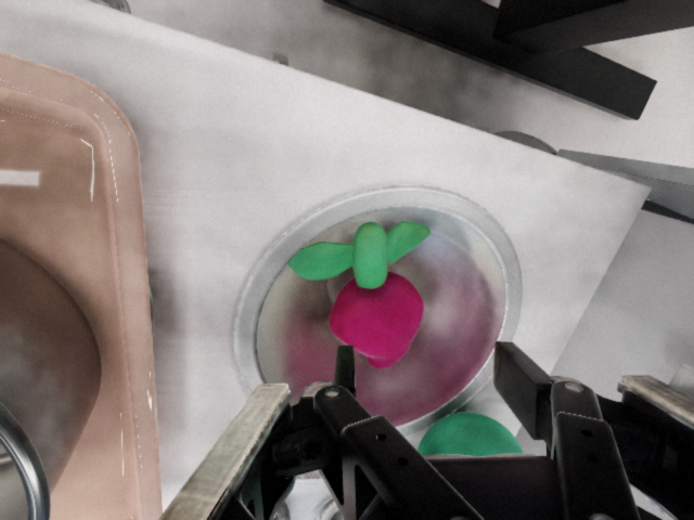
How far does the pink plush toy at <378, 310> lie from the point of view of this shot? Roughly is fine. 0.21 metres.
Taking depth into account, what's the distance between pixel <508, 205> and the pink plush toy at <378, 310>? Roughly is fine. 0.09 metres.
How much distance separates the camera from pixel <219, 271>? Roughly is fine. 0.16 metres.
